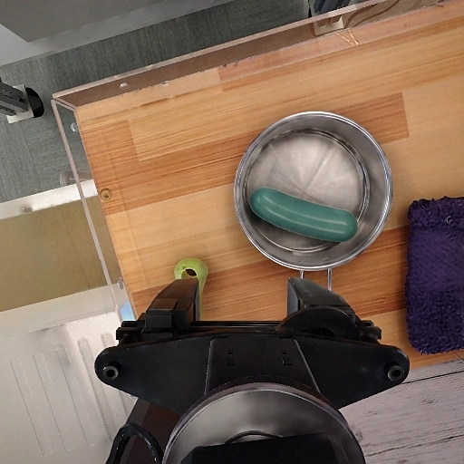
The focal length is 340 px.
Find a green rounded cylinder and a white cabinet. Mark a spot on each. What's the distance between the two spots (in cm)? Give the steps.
Green rounded cylinder: at (312, 225), depth ≈ 21.7 cm
White cabinet: at (66, 194), depth ≈ 32.3 cm
Gap across the image ≈ 21.2 cm
Depth gap = 32.3 - 21.7 = 10.6 cm
Straight-line distance = sqrt(gap across the image^2 + depth gap^2) = sqrt(21.2^2 + 10.6^2) = 23.7 cm
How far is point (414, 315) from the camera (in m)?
0.234
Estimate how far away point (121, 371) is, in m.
0.111
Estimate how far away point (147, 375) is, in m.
0.111
